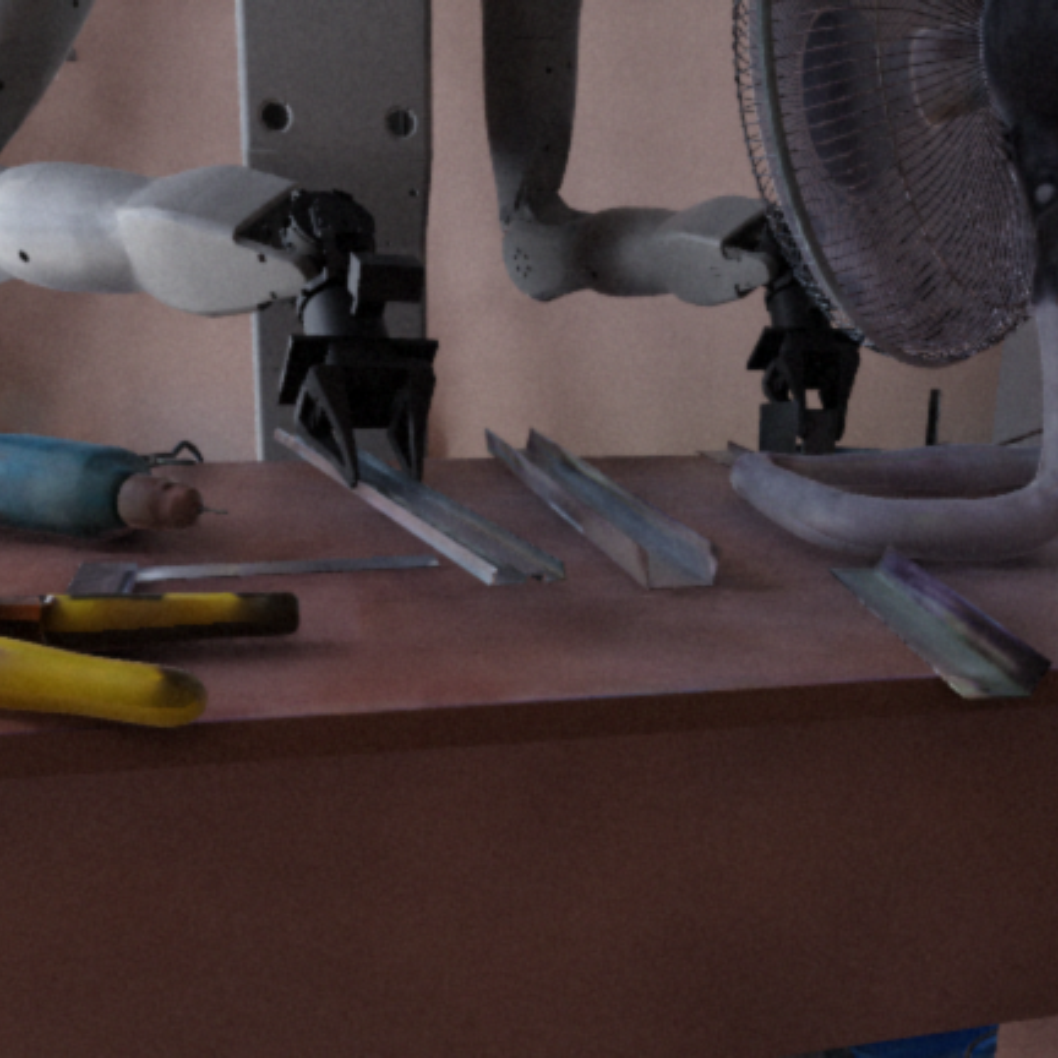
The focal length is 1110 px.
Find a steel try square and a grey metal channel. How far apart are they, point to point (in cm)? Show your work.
Steel try square: pixel (99, 584), depth: about 60.2 cm
Grey metal channel: pixel (449, 527), depth: about 62.5 cm
Gap in the image plane: about 18.9 cm
Depth gap = 62.5 - 60.2 = 2.3 cm
Straight-line distance = sqrt(gap in the image plane^2 + depth gap^2) = sqrt(18.9^2 + 2.3^2) = 19.0 cm
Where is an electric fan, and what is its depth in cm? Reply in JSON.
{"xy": [897, 255], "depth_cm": 76.7}
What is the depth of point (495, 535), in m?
0.620
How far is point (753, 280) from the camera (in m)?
1.129
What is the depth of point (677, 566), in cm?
68.9
